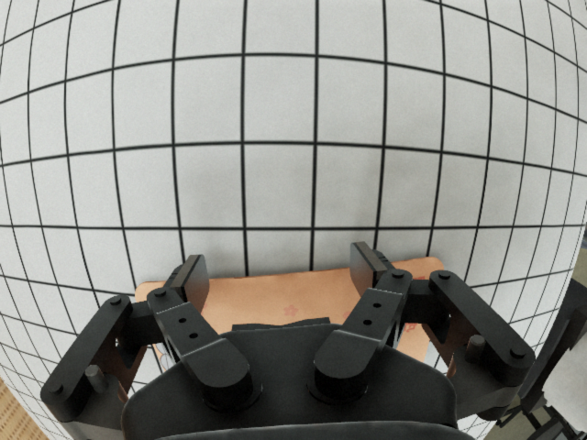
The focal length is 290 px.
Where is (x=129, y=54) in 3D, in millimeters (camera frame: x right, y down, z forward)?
(-92, -93, 125)

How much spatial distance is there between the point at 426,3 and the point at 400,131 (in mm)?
85

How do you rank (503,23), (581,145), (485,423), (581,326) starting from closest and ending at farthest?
(503,23) → (581,145) → (581,326) → (485,423)

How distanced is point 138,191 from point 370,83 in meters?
0.142

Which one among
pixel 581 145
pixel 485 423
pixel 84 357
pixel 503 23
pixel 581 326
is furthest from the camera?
pixel 485 423

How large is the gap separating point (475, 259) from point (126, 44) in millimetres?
265

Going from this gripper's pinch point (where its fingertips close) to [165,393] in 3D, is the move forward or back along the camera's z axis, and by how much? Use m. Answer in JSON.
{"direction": "back", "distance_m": 0.096}

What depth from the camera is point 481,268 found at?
0.180m

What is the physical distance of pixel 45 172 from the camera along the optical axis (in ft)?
0.461

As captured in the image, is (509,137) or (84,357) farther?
(509,137)

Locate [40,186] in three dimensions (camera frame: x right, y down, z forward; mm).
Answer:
(-172, -23, 143)

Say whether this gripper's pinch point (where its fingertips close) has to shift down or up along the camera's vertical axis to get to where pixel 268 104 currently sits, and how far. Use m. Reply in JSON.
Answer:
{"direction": "up", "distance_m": 0.083}

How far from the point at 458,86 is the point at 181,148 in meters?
0.165

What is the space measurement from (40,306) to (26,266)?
0.038 m

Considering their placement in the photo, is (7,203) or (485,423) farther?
(485,423)

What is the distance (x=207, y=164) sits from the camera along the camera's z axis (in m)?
0.148

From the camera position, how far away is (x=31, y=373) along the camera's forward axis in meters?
0.197

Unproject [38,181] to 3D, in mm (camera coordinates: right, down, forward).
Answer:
(-175, -26, 142)

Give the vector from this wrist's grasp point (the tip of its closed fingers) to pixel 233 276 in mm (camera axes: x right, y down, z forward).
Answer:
(-28, 11, 16)

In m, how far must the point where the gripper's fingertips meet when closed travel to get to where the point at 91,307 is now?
0.151

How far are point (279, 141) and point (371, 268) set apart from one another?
79 mm

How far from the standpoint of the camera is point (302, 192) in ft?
0.512

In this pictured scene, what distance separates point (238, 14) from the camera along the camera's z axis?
4.89 inches

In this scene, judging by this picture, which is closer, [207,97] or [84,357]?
[84,357]

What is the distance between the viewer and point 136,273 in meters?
0.165

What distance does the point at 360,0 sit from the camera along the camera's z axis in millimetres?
124

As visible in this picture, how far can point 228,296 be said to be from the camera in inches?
6.65
